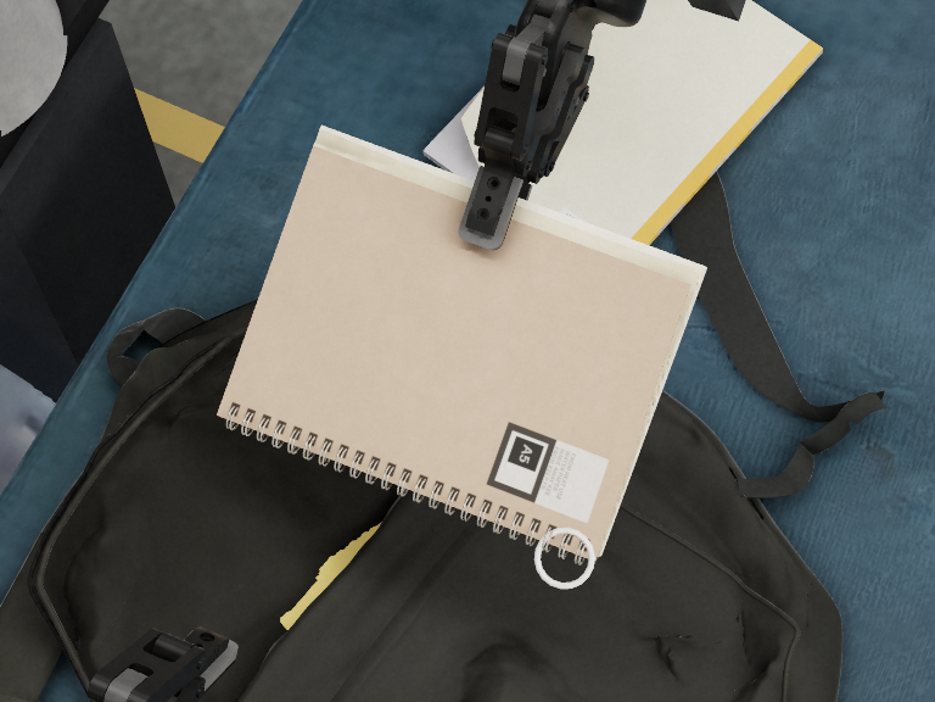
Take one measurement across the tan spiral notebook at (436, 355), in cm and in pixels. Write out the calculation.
Physical span ≈ 20.7 cm
Edge pixels: (261, 291), (646, 432)
Span in pixels = √((646 - 261)² + (432 - 291)²) = 410 px
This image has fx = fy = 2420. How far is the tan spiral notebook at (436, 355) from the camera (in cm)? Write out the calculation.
Distance from the camera = focal length × physical span / span in pixels = 2420 × 20.7 / 410 = 122.2 cm
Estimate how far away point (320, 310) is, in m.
1.212
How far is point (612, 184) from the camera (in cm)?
145.6
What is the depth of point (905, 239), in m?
1.440
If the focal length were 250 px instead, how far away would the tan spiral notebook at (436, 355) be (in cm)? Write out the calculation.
Distance from the camera = focal length × physical span / span in pixels = 250 × 20.7 / 410 = 12.6 cm
